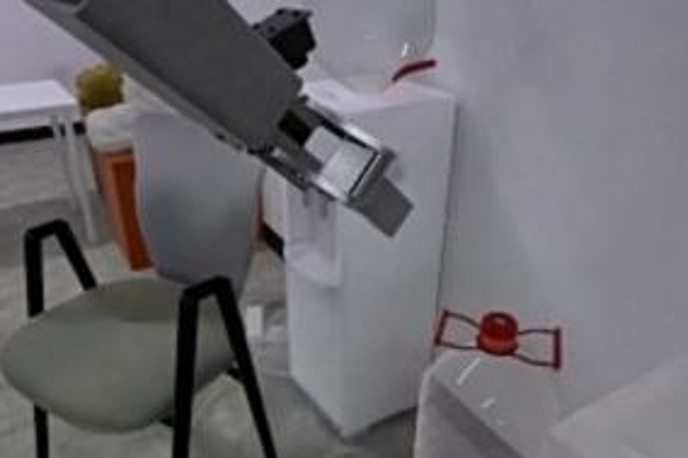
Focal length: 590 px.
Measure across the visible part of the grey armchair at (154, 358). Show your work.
Real size ≈ 46.9 cm
Edges: (0, 366), (251, 354)
Apparent size = sqrt((251 - 0)^2 + (366 - 354)^2) = 251 px
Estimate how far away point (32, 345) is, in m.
1.118
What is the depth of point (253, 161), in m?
1.142
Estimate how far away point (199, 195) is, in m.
1.282
